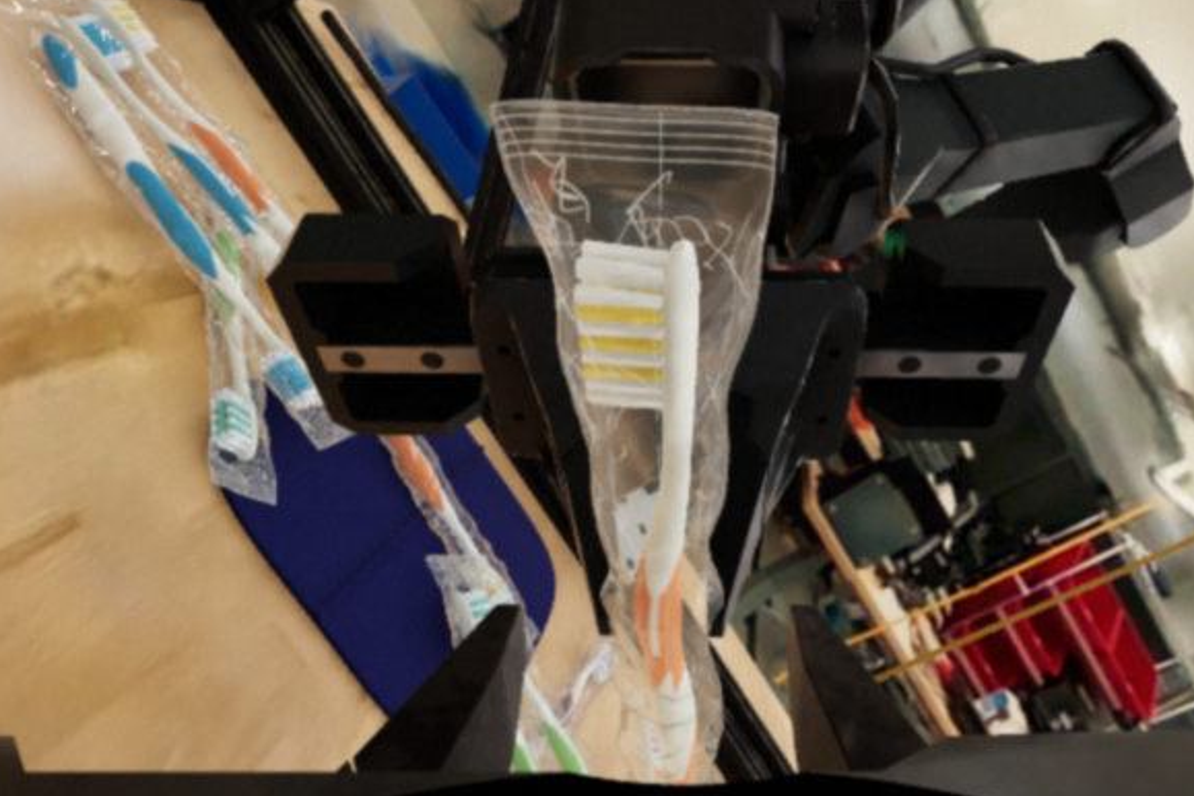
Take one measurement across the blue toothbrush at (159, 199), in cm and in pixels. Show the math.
Physical span ≈ 21.8 cm
Edge pixels: (13, 0), (337, 441)
Span in pixels = √((337 - 13)² + (441 - 0)²) = 547 px
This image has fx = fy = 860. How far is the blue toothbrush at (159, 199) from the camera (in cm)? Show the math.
Distance from the camera = focal length · physical span / span in pixels = 860 · 21.8 / 547 = 34.3 cm
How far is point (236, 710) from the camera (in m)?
0.287
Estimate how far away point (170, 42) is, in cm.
44.5
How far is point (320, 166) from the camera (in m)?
0.511
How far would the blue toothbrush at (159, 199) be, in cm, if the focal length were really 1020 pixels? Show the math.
Distance from the camera = focal length · physical span / span in pixels = 1020 · 21.8 / 547 = 40.7 cm
